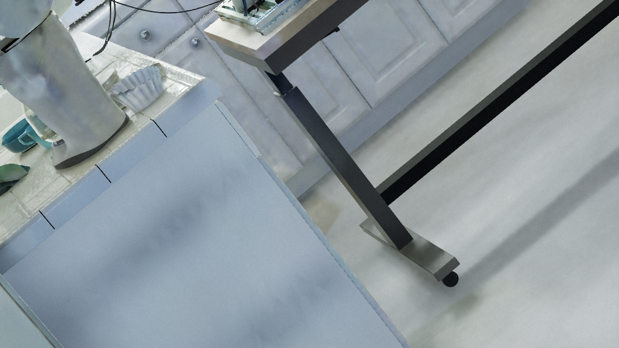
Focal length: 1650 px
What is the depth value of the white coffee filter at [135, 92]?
approx. 3.71 meters

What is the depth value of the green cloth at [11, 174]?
approx. 3.94 meters

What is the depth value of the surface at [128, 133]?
approx. 3.63 meters

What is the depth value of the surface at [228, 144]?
approx. 3.65 meters

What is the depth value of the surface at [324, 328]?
approx. 3.78 meters

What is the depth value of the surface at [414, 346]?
approx. 4.11 meters

